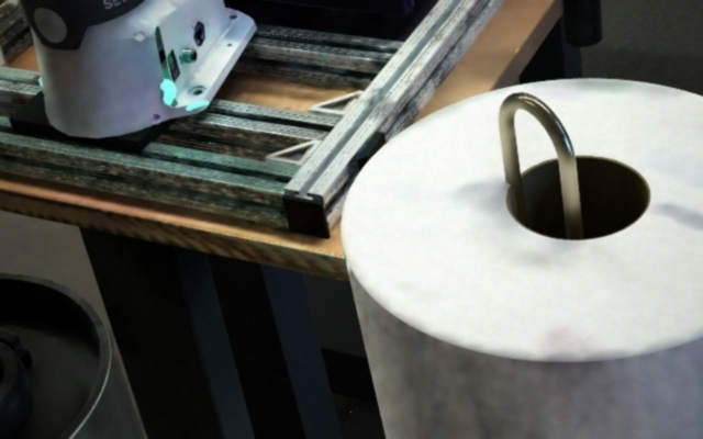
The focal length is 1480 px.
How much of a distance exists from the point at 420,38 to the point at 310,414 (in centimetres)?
53.5

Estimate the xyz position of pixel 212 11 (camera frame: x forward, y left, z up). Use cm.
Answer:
(137.6, 12.9, 19.4)

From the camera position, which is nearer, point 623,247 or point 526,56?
point 623,247

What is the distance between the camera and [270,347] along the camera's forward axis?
1.64m

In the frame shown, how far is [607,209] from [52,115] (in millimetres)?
920

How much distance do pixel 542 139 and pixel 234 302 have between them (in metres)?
1.15

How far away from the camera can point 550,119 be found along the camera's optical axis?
1.427 ft

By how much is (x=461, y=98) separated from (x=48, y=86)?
14.65 inches

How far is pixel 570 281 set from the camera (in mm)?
429

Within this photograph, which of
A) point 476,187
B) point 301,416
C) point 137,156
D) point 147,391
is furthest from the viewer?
point 301,416

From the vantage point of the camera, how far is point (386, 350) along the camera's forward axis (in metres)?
0.45

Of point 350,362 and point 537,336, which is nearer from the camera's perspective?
point 537,336

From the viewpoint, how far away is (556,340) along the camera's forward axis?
1.344 ft

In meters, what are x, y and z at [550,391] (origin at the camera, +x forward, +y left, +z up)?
(0.412, -0.056, -0.048)

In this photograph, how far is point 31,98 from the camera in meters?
1.42

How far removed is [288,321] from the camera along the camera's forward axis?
1631 mm

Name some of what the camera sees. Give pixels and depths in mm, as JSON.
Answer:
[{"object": "paper towel holder", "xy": [514, 176], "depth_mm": 470}]

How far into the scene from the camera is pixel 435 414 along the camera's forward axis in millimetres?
444
